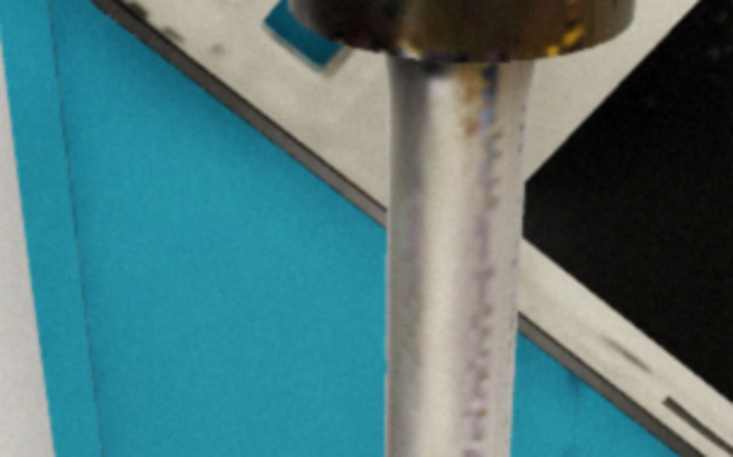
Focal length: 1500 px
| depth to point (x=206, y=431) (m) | 0.174 |
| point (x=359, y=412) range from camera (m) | 0.172 |
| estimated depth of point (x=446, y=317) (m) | 0.087 |
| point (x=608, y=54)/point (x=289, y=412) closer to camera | point (x=608, y=54) |
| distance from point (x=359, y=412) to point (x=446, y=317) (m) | 0.086 |
